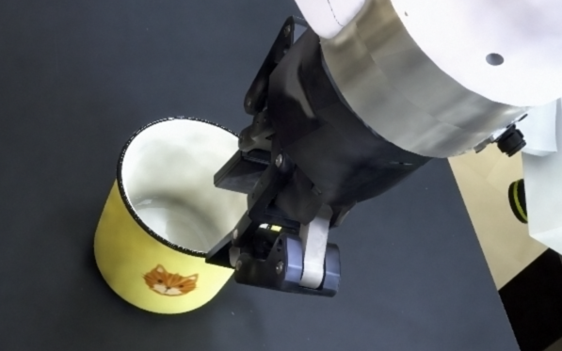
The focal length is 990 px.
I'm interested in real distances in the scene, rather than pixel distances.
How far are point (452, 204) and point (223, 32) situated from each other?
222mm

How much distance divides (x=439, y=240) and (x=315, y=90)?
38.5 cm

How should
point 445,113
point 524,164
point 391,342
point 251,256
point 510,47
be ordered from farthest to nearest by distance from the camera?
point 391,342
point 251,256
point 524,164
point 445,113
point 510,47

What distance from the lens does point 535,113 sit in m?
0.394

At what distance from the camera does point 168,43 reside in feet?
2.434

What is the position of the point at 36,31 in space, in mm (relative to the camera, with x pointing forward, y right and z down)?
(701, -171, -101)

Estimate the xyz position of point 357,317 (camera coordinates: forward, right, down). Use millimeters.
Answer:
(665, 51, 96)

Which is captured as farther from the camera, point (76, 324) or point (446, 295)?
point (446, 295)

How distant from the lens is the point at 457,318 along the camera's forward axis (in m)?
0.697

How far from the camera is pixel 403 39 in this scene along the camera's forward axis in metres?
0.318

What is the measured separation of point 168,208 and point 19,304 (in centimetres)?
11.4

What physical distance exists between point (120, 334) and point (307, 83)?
0.273 meters

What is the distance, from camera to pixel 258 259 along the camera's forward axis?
441mm

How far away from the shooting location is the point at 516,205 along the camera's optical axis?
40.7cm

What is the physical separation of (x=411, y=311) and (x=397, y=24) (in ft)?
1.307

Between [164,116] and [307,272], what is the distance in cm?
31.3

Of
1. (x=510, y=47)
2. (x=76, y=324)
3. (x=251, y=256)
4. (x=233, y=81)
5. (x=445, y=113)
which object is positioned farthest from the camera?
(x=233, y=81)

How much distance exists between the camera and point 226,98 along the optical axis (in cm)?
73.3

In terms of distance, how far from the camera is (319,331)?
0.647 m

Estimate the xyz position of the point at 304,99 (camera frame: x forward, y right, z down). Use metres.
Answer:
(0.381, 0.009, -0.029)

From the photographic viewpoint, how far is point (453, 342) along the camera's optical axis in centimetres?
68.3

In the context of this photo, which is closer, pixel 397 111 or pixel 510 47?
pixel 510 47

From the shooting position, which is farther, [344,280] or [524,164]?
[344,280]
